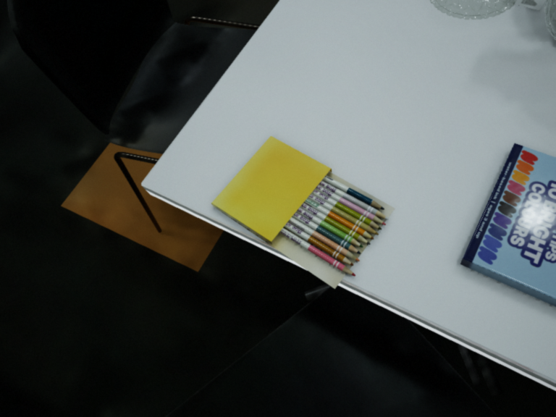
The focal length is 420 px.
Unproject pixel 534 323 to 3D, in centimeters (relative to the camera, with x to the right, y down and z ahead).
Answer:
(25.2, 11.3, 40.9)

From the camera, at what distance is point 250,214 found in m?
0.503

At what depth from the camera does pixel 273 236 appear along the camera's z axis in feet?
1.590

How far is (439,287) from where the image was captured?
1.441 ft

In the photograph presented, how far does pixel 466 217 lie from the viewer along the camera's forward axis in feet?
1.541

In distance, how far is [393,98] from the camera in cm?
56.2

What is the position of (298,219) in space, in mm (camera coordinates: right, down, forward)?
(24, 13, 494)

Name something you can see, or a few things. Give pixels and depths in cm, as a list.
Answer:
- olive pencil (339, 205): 49.2 cm
- brown pencil (305, 236): 48.1 cm
- green pencil (350, 240): 47.0 cm
- yellow pencil pack (288, 181): 51.6 cm

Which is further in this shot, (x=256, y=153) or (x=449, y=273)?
(x=256, y=153)

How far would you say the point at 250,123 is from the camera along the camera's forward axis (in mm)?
582

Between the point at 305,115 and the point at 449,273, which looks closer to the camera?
the point at 449,273

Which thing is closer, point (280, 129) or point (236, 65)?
point (280, 129)

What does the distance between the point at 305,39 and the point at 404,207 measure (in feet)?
1.047

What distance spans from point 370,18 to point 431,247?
1.251 feet

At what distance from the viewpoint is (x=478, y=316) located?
0.420 m

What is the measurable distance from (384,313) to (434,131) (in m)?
0.295

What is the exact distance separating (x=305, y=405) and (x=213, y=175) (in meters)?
0.364

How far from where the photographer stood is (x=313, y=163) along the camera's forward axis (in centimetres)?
52.2
